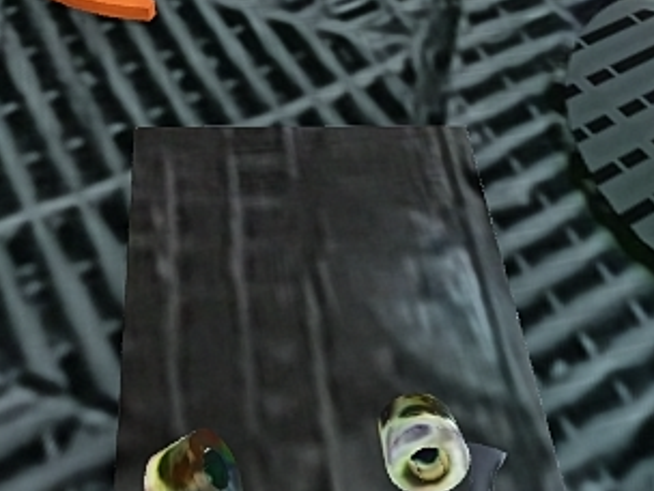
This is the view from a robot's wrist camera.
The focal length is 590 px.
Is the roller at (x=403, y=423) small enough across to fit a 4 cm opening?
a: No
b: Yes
b
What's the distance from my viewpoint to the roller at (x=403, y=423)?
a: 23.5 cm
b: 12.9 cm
b
